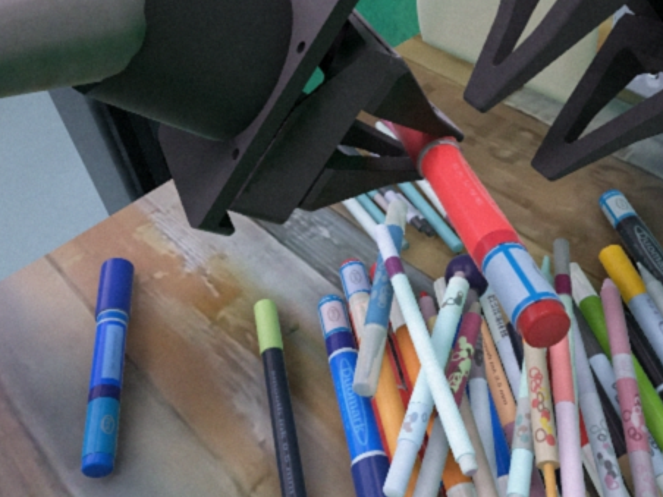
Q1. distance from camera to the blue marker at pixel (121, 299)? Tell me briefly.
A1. That's 0.412 m.

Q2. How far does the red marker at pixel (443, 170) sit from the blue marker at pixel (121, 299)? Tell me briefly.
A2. approx 0.239 m

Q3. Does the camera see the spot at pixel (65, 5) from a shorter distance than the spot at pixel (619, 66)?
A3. yes

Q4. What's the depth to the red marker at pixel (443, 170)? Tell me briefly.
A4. I'd estimate 0.249 m.

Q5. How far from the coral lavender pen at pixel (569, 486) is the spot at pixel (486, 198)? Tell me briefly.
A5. Roughly 0.130 m.

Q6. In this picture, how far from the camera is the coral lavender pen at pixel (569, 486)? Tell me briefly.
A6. 0.276 m or so.

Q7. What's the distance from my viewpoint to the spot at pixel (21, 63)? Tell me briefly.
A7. Roughly 0.165 m from the viewpoint.

